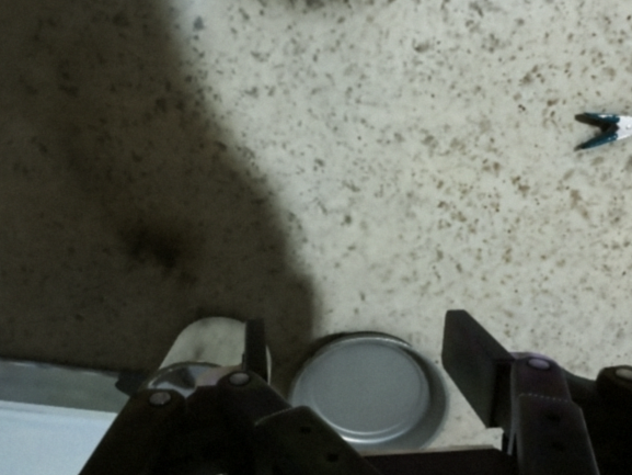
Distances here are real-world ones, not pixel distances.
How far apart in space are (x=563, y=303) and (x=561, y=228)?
64 mm

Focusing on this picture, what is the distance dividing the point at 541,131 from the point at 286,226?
19.3cm

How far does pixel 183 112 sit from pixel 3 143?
142 mm

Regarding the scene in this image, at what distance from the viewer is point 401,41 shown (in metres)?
0.343

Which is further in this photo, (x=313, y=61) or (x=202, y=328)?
(x=202, y=328)

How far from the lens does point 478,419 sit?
1.474 ft

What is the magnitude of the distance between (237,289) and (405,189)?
0.512ft

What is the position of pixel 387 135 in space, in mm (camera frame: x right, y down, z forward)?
(50, -72, 364)

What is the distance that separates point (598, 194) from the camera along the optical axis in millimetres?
377

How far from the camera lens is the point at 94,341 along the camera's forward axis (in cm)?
42.7

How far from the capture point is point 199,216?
1.267 ft

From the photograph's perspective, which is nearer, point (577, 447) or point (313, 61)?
point (577, 447)

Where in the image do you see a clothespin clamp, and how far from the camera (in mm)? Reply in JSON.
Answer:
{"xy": [628, 123], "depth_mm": 347}

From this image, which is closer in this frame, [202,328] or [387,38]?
[387,38]

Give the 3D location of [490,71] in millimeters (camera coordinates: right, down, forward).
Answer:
(116, -111, 349)

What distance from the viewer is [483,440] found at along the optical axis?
0.457 meters

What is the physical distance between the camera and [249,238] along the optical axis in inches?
15.43

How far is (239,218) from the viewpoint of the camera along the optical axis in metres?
0.386
